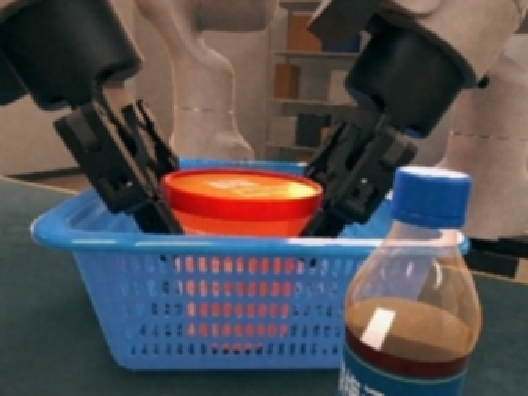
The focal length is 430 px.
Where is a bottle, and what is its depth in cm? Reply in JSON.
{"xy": [405, 338], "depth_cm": 16.5}
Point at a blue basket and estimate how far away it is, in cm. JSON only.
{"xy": [132, 274], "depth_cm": 25.1}
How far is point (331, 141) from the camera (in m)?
0.333
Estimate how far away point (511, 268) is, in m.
0.600
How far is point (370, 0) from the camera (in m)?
0.253
